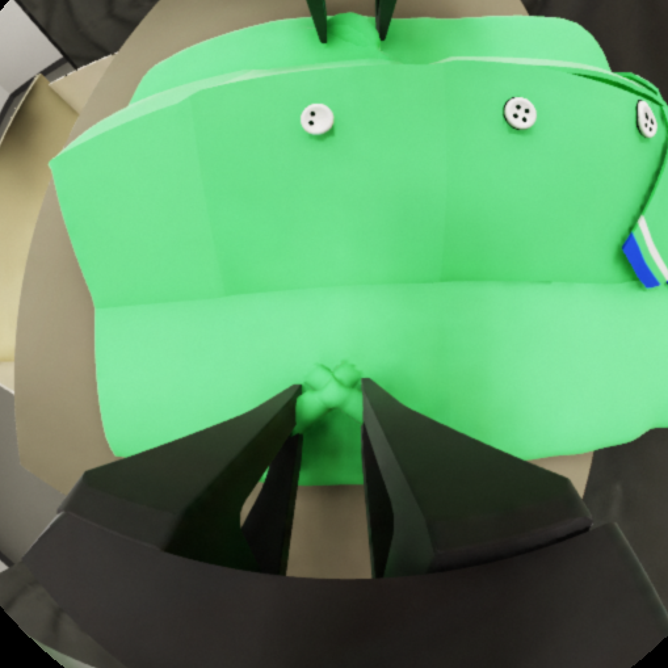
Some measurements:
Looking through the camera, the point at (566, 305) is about 0.10 meters away.
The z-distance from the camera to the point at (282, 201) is 0.10 meters.
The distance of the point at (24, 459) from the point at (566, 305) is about 0.33 meters.
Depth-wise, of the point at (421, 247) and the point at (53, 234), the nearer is the point at (421, 247).
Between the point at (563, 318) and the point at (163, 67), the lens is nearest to the point at (563, 318).
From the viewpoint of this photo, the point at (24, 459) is 0.13 meters away.
